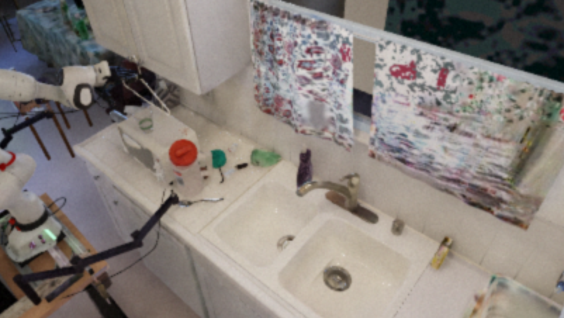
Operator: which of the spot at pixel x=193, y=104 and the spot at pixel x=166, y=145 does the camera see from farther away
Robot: the spot at pixel x=193, y=104
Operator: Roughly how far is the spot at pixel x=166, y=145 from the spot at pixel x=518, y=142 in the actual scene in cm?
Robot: about 134 cm
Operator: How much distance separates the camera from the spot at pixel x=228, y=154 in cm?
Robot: about 208 cm
